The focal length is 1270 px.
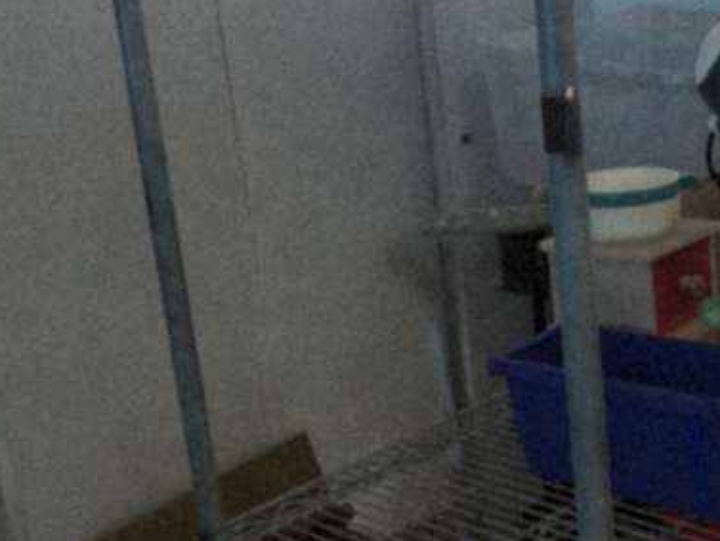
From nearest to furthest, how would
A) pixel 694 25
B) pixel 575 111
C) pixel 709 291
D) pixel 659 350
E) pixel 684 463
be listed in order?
pixel 575 111
pixel 684 463
pixel 659 350
pixel 709 291
pixel 694 25

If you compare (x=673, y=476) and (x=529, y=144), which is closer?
(x=673, y=476)

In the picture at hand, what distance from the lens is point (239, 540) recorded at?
135.5 centimetres

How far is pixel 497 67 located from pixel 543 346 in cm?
96.0

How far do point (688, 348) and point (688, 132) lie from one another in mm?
751

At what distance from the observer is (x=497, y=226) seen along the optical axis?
2.142 meters

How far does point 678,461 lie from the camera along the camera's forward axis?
3.925 ft

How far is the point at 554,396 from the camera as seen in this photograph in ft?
4.206

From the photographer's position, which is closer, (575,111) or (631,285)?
(575,111)

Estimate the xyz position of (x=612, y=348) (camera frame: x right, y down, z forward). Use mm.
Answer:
(273, 85, 1365)

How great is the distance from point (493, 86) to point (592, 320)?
1.435 m

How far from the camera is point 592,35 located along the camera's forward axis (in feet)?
7.770

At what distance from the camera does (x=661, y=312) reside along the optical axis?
53.53 inches

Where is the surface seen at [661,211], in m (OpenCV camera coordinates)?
(0.327, -0.064, 1.360)

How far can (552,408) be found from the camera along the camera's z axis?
129.0cm

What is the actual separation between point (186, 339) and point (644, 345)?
0.478 m

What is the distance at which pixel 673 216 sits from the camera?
4.506 ft
